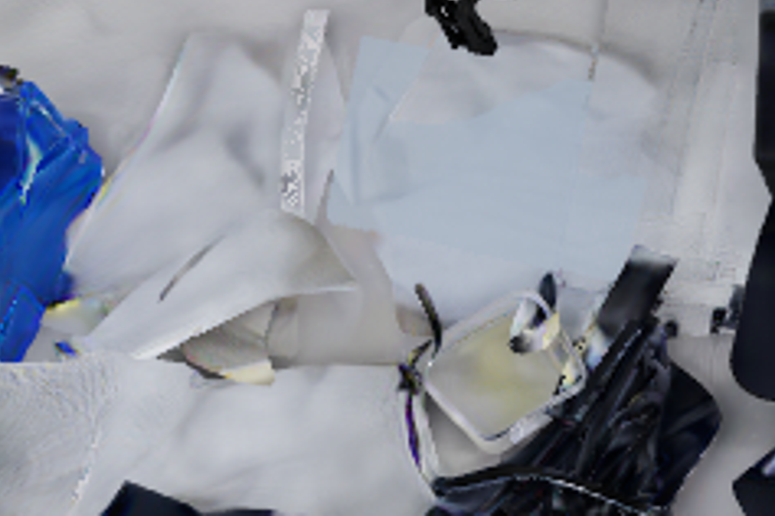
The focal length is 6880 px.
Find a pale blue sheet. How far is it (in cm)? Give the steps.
Location: (465, 184)
Edge pixels: (343, 129), (643, 193)
Span in the image = √((643 - 343)² + (193 - 129)²) = 307 px
Real span ≈ 20.0 cm
Distance from the camera = focal length × real span / span in the image = 6880 × 20.0 / 307 = 448.2 cm
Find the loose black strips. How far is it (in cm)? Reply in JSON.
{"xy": [655, 266], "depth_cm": 426.3}
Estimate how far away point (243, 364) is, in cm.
430.1
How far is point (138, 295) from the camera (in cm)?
435.5
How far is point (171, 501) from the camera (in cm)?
417.7
